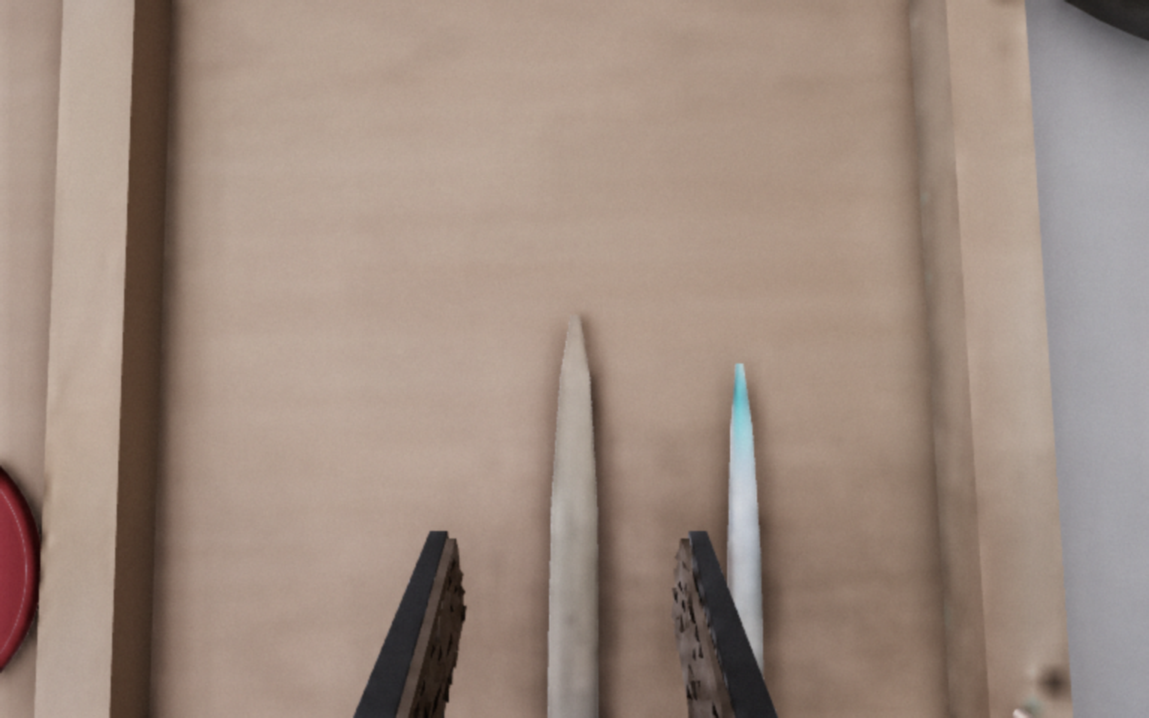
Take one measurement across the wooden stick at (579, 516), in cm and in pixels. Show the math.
True size ≈ 1.4 cm
Endpoints: (550, 516), (596, 516)
Size in pixels = 596 - 550 = 46 px
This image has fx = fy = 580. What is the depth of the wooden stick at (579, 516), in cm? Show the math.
Distance from the camera = focal length × true size / size in pixels = 580 × 1.4 / 46 = 17.7 cm
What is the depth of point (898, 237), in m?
0.184
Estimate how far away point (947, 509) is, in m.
0.176
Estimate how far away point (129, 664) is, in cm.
16.9
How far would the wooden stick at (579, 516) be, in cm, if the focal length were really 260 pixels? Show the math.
Distance from the camera = focal length × true size / size in pixels = 260 × 1.4 / 46 = 7.9 cm
